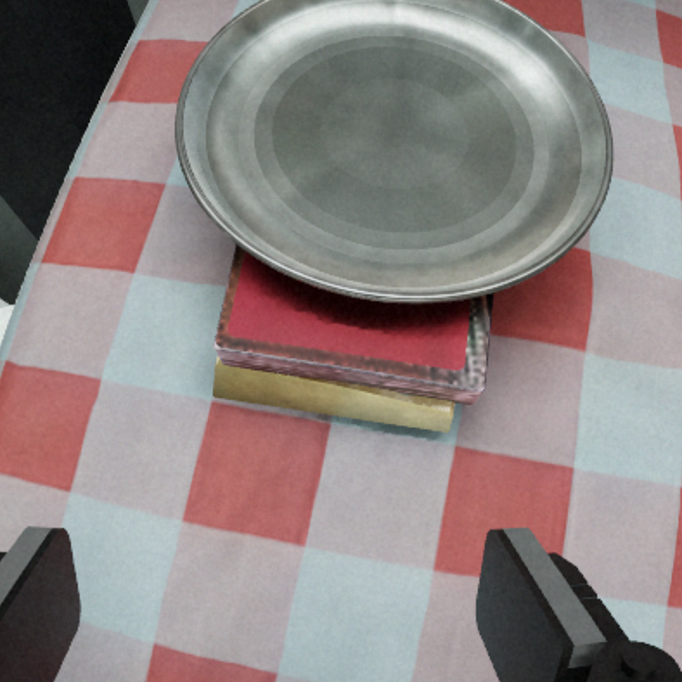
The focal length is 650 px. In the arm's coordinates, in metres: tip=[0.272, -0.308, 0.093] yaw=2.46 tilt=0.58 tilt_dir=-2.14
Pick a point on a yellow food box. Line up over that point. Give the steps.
Yellow food box: at (390, 405)
Where the gripper would land: (301, 573)
Offset right in the picture ~ 0.028 m
Offset up in the picture ~ 0.048 m
Picture right, in the arm's axes = (cos(yaw), sin(yaw)) = (cos(2.46), sin(2.46)) = (-0.777, 0.630)
Picture up, in the arm's axes = (-sin(yaw), cos(yaw)) = (-0.630, -0.777)
Move = offset right * picture right + offset up * picture up = 0.028 * (-0.777, 0.630) + 0.048 * (-0.630, -0.777) = (-0.052, -0.020) m
New position = tip + move = (0.272, -0.308) + (-0.052, -0.020) = (0.220, -0.328) m
Distance to move = sqrt((-0.052)**2 + (-0.020)**2) = 0.056 m
Lined up before the move (within 0.02 m)? 0.056 >= 0.02, so no
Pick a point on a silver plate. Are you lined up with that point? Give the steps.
Silver plate: at (373, 139)
Where the gripper would land: (301, 573)
Offset right in the picture ~ 0.027 m
Offset up in the picture ~ 0.132 m
Picture right, in the arm's axes = (cos(yaw), sin(yaw)) = (cos(2.46), sin(2.46)) = (-0.777, 0.630)
Picture up, in the arm's axes = (-sin(yaw), cos(yaw)) = (-0.630, -0.777)
Move = offset right * picture right + offset up * picture up = 0.027 * (-0.777, 0.630) + 0.132 * (-0.630, -0.777) = (-0.104, -0.086) m
New position = tip + move = (0.272, -0.308) + (-0.104, -0.086) = (0.168, -0.394) m
Distance to move = sqrt((-0.104)**2 + (-0.086)**2) = 0.135 m
Lined up (within 0.02 m)? 0.135 >= 0.02, so no
